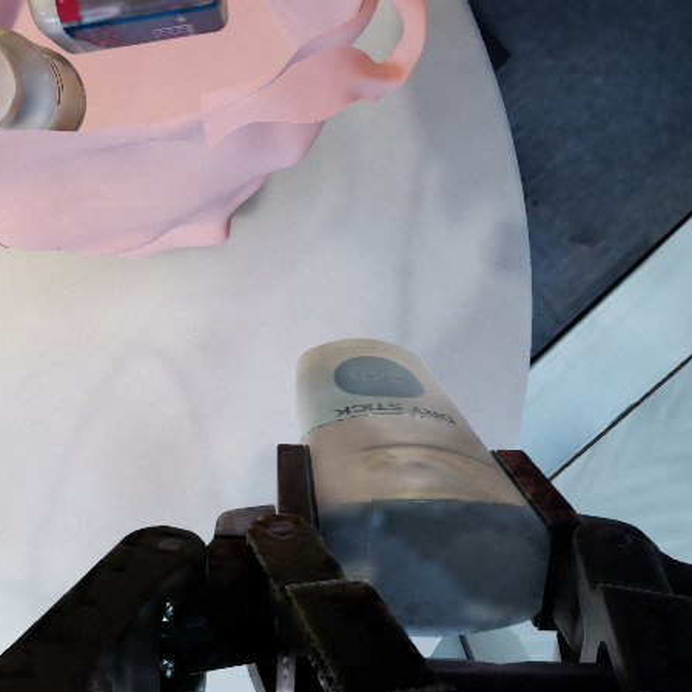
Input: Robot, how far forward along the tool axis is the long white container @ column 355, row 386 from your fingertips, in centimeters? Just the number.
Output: 3.0
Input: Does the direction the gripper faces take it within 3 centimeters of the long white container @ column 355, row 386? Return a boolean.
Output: true
